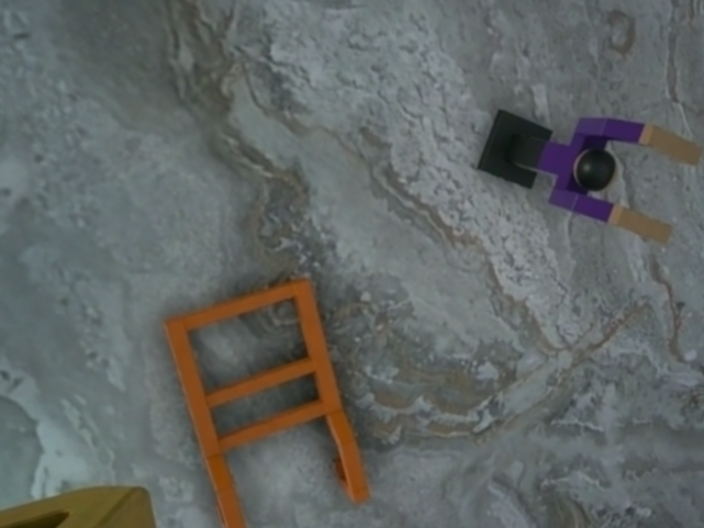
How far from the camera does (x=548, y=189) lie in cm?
30.5

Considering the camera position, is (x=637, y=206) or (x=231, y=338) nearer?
(x=231, y=338)

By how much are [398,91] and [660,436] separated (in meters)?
0.17

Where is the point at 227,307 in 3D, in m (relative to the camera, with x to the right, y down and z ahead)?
(-0.035, 0.013, 0.272)

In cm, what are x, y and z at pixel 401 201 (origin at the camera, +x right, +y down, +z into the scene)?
(1.5, -1.9, 28.8)

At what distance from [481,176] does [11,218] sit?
0.452 ft

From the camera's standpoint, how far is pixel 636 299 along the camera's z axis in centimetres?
32.8

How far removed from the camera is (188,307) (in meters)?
0.27

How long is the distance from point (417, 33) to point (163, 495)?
0.515 feet

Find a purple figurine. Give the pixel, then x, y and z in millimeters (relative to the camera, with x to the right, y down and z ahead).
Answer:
(517, 163), at (51, -31, 283)

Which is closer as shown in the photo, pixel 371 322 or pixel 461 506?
pixel 371 322

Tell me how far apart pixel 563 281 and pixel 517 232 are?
0.03 metres

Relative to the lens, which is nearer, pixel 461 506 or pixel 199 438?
pixel 199 438

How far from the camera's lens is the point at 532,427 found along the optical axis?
0.33m

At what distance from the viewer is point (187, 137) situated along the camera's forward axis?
26.2cm

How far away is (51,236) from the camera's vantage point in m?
0.26

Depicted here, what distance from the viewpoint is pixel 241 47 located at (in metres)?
0.26

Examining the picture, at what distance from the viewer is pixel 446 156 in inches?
11.40
